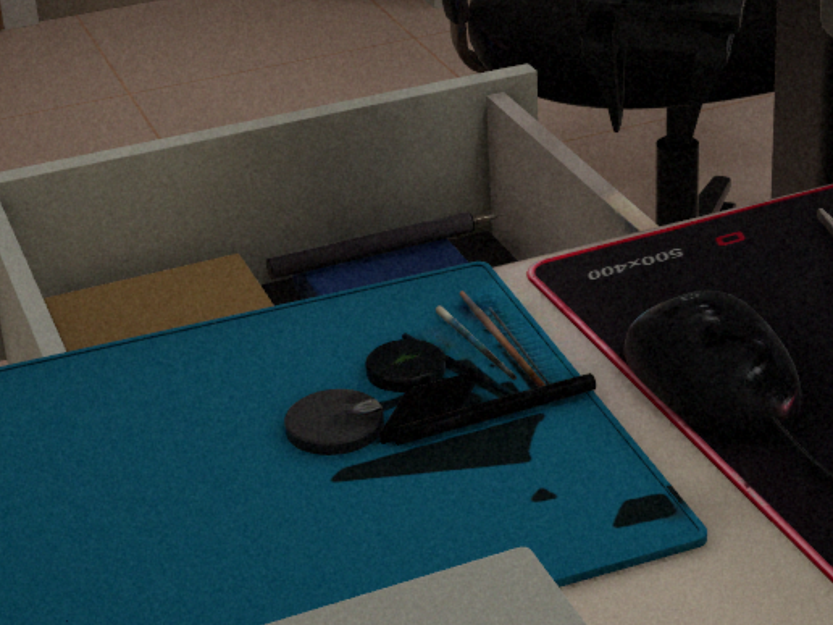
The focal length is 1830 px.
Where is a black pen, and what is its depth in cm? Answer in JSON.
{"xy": [491, 406], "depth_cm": 95.7}
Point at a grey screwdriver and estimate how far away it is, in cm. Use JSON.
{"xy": [367, 243], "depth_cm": 139.4}
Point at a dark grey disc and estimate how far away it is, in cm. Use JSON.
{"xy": [334, 415], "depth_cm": 95.7}
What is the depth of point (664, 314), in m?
0.984
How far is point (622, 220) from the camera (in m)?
1.261
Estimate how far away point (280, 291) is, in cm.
142.1
